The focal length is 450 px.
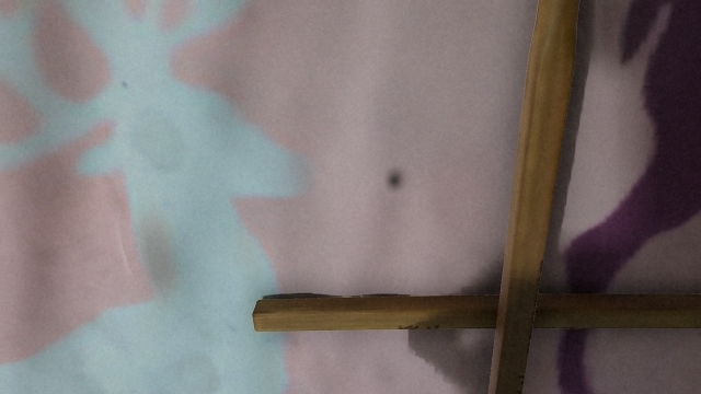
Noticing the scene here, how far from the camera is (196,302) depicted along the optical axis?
0.428 feet

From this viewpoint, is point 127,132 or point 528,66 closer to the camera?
point 528,66

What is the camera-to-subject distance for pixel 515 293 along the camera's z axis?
0.342 ft

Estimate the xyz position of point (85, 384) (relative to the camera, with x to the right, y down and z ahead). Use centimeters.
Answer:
(-8.2, 5.9, 14.1)

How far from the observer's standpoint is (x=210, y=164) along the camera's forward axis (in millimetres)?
109

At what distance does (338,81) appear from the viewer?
0.335 ft

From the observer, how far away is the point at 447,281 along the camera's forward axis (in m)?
0.119

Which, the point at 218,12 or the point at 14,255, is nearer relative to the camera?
the point at 218,12

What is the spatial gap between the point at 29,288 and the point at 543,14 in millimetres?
146

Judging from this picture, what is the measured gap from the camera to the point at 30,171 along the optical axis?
0.369ft

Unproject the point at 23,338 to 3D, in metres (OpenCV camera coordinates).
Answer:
(-0.096, 0.042, 0.133)

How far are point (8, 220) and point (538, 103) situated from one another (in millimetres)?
130

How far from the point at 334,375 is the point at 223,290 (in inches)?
1.66

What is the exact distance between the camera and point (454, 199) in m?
0.110

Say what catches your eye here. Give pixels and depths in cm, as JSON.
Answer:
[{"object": "tan bamboo chopstick", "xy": [553, 39], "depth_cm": 8.1}]

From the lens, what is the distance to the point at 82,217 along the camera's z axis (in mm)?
124

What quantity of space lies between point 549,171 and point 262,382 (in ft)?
0.335

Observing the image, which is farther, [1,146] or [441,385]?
[441,385]
